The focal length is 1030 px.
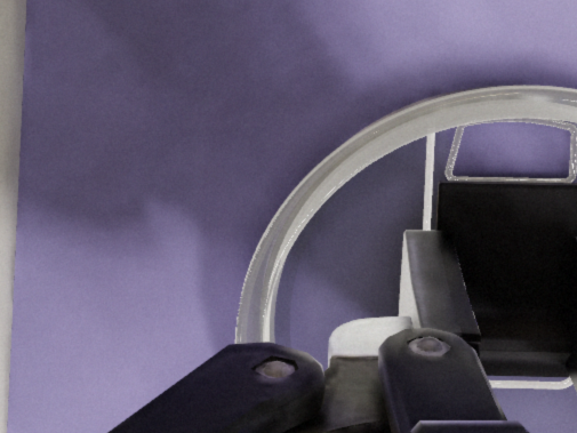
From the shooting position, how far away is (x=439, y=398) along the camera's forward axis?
11.1 centimetres

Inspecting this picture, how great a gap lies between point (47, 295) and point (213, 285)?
0.029 m

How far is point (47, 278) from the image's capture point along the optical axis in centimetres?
17.6

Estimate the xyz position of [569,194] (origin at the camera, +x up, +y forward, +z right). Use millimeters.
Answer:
(3, 162, 44)

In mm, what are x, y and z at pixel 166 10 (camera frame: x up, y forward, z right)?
(32, 159, -19)

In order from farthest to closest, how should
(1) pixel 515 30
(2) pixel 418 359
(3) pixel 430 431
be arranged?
1. (1) pixel 515 30
2. (2) pixel 418 359
3. (3) pixel 430 431

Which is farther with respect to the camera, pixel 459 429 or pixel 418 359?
pixel 418 359

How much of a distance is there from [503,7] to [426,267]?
4.2 cm

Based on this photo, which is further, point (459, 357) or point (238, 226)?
point (238, 226)

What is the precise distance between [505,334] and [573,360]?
0.44 inches

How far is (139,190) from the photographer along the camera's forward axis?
0.557 feet

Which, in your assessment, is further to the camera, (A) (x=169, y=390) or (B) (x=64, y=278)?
(B) (x=64, y=278)

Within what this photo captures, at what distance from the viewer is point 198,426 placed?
0.348 ft

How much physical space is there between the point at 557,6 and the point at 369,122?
34 millimetres

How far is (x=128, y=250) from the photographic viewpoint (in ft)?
0.570

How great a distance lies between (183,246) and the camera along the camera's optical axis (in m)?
0.173

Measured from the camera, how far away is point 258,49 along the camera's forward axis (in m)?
0.161

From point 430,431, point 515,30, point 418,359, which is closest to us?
point 430,431

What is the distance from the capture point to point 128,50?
0.161 meters

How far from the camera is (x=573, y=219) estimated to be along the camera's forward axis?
0.536 ft

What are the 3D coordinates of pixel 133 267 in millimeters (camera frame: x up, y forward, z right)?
(-9, 175, -26)

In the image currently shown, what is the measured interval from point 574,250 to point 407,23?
0.044 m
